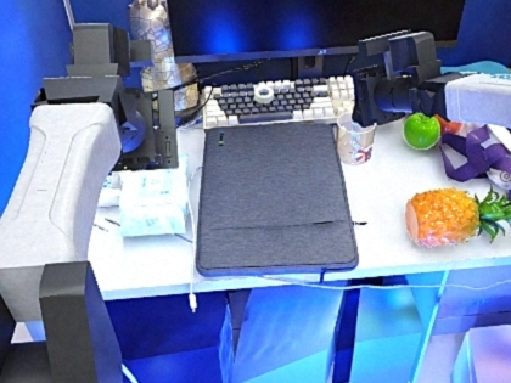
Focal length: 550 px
Q: Planning a pinch grasp: is the gray bag at [295, 191] narrower than the 50 cm finger gap? Answer yes or no.
A: yes
Q: Work out how far the gray bag at [295, 191] is from the camera's viewpoint. (Unit: cm)
A: 106 cm
